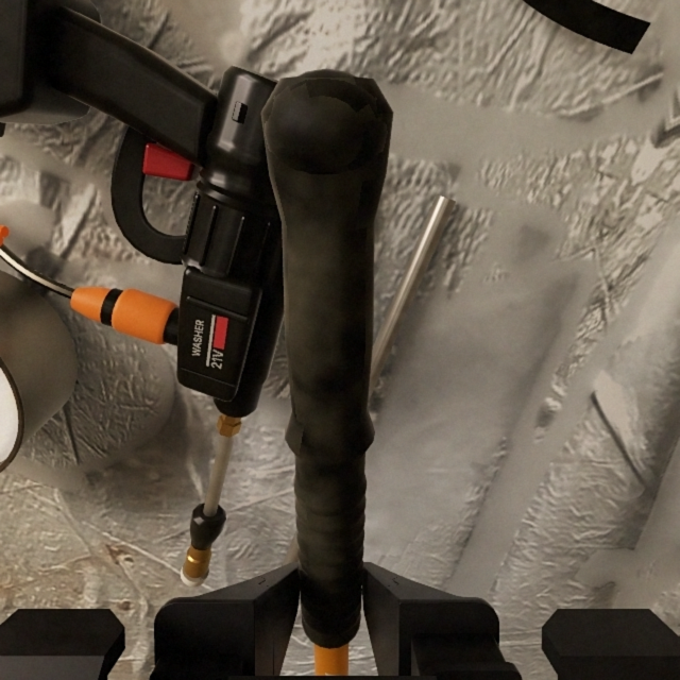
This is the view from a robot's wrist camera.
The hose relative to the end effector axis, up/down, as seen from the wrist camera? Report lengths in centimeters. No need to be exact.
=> Up: 14 cm.
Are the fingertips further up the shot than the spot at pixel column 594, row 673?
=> Yes.
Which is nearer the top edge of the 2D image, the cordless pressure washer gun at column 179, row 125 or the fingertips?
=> The cordless pressure washer gun at column 179, row 125.
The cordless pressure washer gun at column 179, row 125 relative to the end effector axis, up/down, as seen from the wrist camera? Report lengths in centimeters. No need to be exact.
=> Up: 20 cm.
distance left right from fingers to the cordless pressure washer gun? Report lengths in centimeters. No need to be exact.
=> Left: 7 cm.
